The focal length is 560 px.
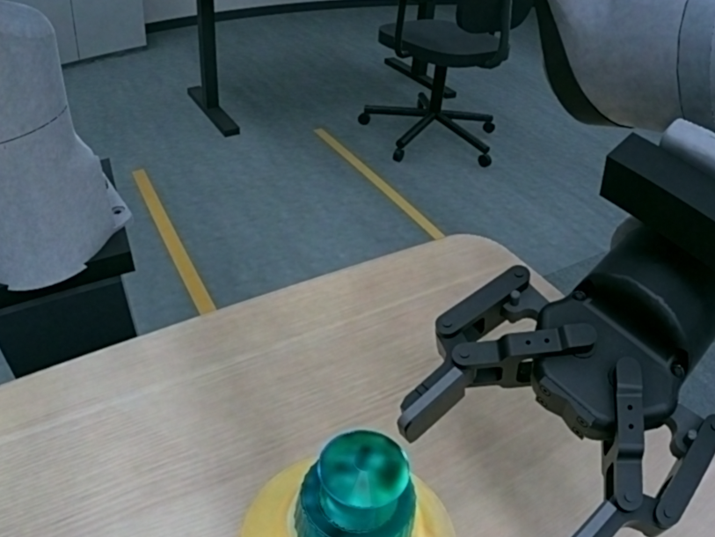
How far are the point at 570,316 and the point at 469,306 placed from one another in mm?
51

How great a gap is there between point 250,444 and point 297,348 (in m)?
0.097

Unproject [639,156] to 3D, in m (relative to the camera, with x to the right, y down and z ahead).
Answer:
(0.127, -0.053, 0.228)

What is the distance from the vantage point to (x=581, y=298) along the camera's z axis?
26.6cm

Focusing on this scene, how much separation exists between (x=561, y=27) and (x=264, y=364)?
319 mm

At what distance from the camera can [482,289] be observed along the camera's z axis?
0.911ft

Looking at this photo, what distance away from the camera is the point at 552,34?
0.304m

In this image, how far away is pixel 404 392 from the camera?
1.363ft

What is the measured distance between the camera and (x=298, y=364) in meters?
0.429

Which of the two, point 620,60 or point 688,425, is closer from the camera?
point 688,425

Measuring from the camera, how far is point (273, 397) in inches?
15.82

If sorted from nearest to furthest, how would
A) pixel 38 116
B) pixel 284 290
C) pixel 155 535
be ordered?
pixel 155 535, pixel 38 116, pixel 284 290

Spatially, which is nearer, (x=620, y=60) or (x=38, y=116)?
(x=620, y=60)

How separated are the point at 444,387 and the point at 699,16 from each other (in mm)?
231

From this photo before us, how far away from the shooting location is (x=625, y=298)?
24.2 cm

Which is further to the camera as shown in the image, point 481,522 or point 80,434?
point 80,434

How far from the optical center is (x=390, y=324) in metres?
0.471

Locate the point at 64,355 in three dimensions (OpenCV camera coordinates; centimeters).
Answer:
(-29.6, 8.3, 50.7)

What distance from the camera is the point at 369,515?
0.109m

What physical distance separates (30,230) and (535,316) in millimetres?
404

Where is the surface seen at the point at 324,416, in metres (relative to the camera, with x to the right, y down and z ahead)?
(-0.023, 0.107, 0.392)

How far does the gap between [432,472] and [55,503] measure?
26.0 cm

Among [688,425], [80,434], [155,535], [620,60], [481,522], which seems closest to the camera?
[688,425]
